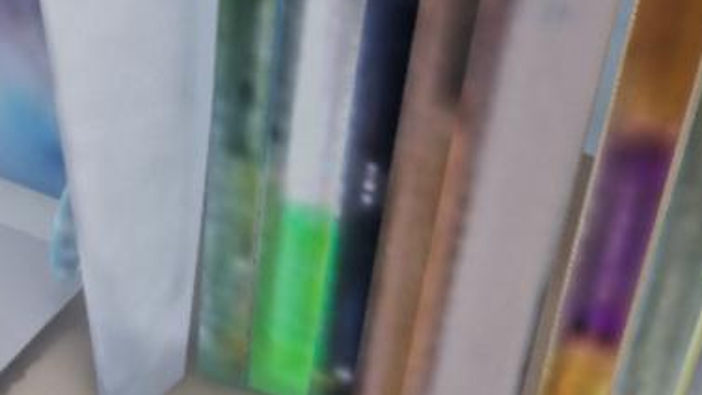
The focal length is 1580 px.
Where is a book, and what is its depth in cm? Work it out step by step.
Pixel: (473, 332)
Edges: (451, 150), (574, 181)
Size in pixels = √((574 - 451)² + (181 - 150)²) = 127 px
Real size ≈ 3.4 cm
Depth = focal length · real size / size in pixels = 1580 · 3.4 / 127 = 42.3 cm
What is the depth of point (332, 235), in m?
0.47
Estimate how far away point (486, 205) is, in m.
0.43
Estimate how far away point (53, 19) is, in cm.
43.0
